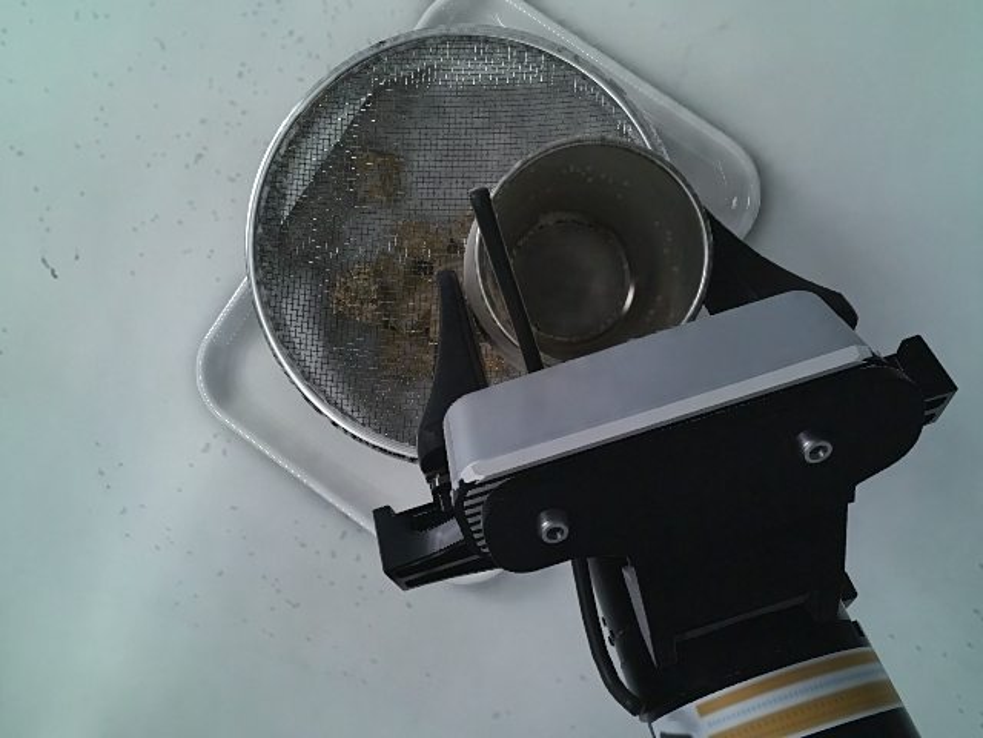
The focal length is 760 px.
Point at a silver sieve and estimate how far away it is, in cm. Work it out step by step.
Pixel: (599, 88)
Opposite edges: (283, 371), (557, 44)
Span in the image = √((557 - 283)² + (371 - 44)²) = 427 px
Real span ≈ 18.7 cm
Distance from the camera = focal length · real span / span in the image = 760 · 18.7 / 427 = 33.3 cm
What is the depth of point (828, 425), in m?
0.125
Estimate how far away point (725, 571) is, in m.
0.144
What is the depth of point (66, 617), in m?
0.409
